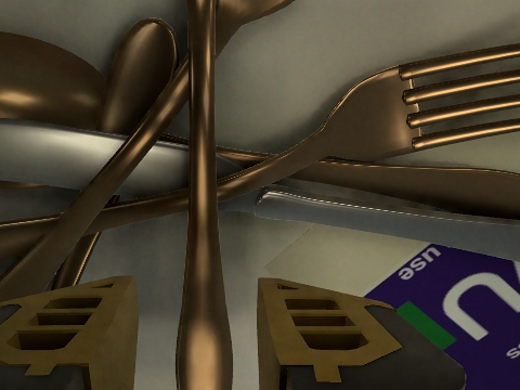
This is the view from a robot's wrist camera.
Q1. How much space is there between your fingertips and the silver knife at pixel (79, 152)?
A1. 48 mm

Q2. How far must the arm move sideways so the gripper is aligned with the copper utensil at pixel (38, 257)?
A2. left by 45 mm

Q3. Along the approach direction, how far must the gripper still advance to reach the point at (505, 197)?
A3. 34 mm

